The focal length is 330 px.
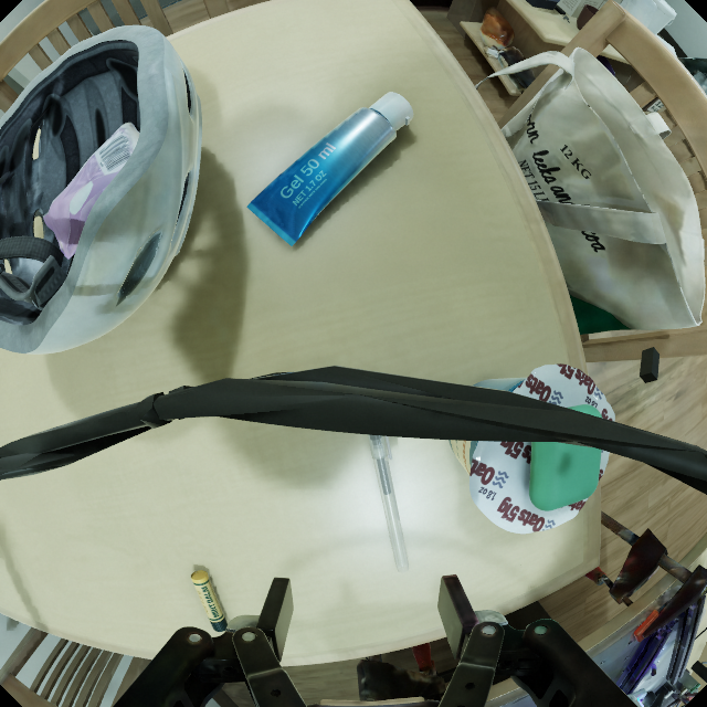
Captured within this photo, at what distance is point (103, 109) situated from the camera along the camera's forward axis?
0.175 m

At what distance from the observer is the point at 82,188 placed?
17.2cm

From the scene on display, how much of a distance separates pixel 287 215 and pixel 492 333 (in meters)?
0.175

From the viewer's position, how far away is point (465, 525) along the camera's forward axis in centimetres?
23.5

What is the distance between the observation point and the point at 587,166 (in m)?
0.235

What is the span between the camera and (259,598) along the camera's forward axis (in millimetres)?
233

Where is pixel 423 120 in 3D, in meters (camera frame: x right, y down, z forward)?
(0.061, -0.203, 0.238)

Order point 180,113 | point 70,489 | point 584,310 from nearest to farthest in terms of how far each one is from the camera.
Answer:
1. point 180,113
2. point 70,489
3. point 584,310

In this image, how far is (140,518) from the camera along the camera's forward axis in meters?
0.233

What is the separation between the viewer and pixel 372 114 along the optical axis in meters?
0.209

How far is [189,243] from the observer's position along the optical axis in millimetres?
235

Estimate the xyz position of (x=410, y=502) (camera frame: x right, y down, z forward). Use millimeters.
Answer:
(43, 113, 235)

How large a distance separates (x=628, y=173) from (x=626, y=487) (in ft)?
4.728

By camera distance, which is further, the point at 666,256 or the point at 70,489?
the point at 70,489

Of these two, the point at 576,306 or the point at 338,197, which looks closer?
the point at 338,197

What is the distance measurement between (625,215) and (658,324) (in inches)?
5.85

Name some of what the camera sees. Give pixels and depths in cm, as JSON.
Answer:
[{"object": "blue tube", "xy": [305, 199], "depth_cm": 22.3}, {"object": "small yellow tube", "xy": [207, 601], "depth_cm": 21.7}]

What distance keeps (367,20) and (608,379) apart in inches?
51.99
